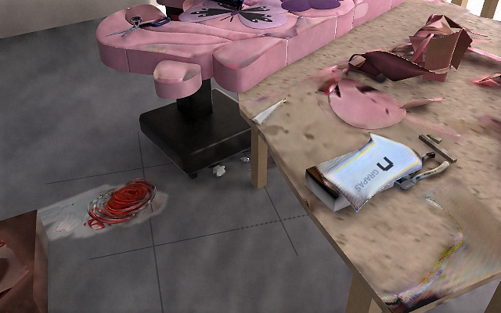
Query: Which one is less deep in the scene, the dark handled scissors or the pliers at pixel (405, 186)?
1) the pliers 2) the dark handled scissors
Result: 1
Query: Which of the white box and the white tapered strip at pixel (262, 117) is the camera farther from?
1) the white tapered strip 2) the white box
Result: 1
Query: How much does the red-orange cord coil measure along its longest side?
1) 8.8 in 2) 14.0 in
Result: 2
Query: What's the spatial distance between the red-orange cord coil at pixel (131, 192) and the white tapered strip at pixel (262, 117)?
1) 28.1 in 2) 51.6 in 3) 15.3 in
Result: 2
